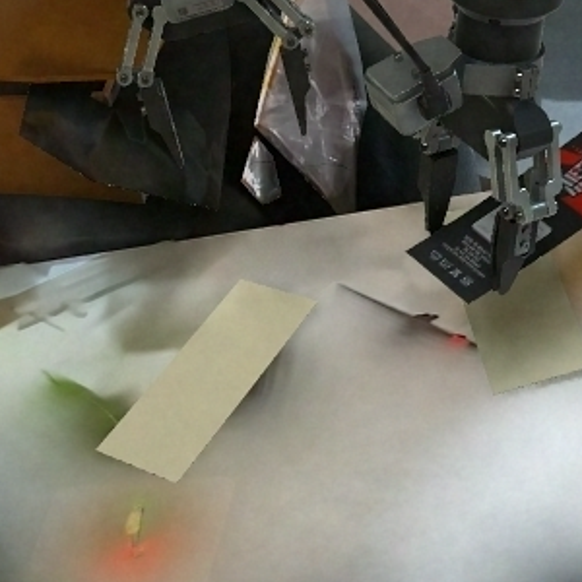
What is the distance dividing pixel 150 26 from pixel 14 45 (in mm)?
201

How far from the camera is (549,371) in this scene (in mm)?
1158

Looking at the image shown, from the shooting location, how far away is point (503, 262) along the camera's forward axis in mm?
1102

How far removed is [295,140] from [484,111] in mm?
335

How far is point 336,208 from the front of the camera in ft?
4.478

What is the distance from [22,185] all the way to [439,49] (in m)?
0.461

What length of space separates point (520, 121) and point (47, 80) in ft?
1.260

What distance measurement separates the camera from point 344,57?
142.1 centimetres

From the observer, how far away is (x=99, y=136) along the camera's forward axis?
1305 millimetres

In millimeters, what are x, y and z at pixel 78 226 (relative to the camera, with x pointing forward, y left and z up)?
(1392, 157, 48)

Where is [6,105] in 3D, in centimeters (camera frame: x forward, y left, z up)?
(135.0, 20.5, 13.3)

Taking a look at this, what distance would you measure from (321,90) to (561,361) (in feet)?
1.131

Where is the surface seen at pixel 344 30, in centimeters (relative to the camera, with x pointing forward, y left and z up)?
(143.5, -4.1, 20.0)

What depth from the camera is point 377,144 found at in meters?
1.400

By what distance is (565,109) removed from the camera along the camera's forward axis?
1.721 meters

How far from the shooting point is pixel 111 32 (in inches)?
51.42

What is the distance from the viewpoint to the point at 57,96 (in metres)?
1.310
